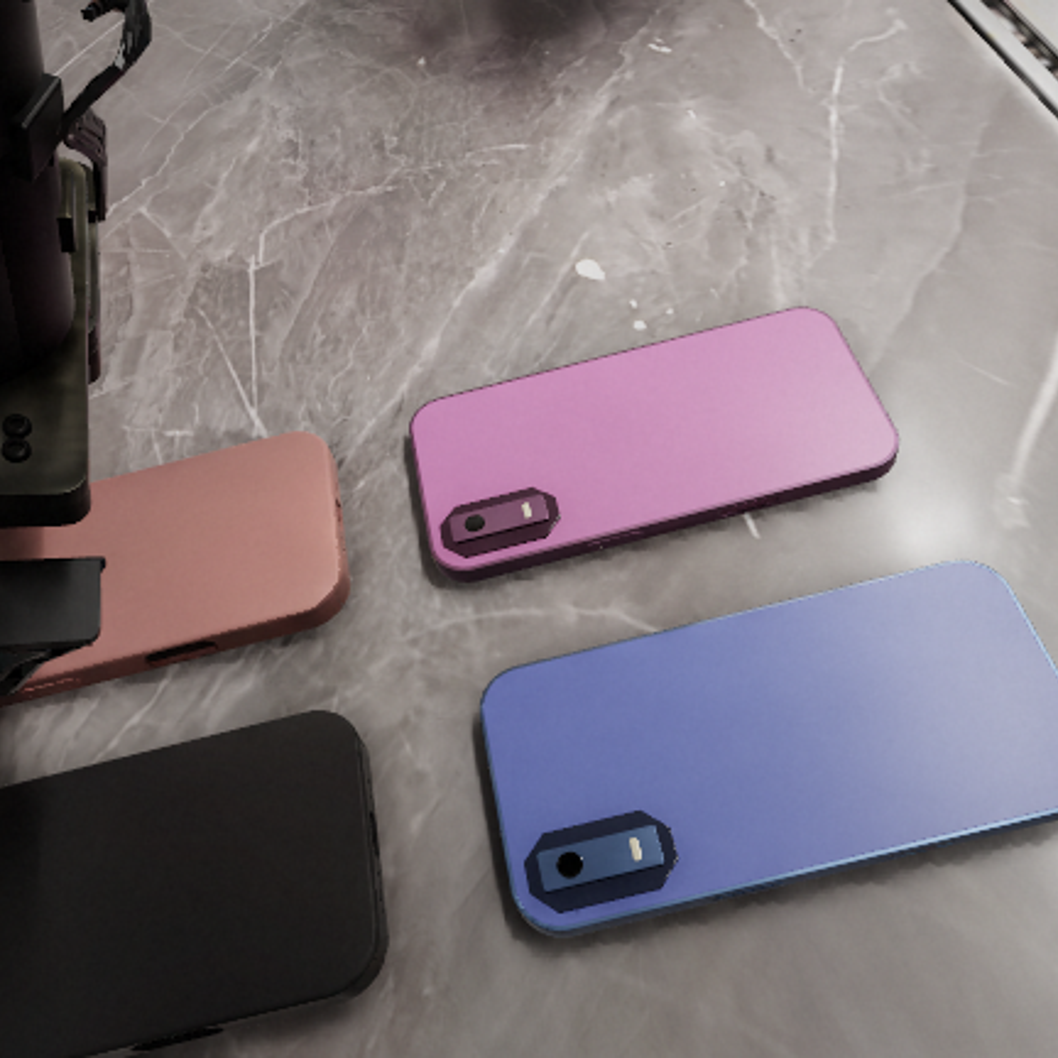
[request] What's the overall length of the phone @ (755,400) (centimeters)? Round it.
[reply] ~15 cm
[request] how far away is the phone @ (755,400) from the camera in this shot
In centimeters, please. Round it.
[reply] ~32 cm
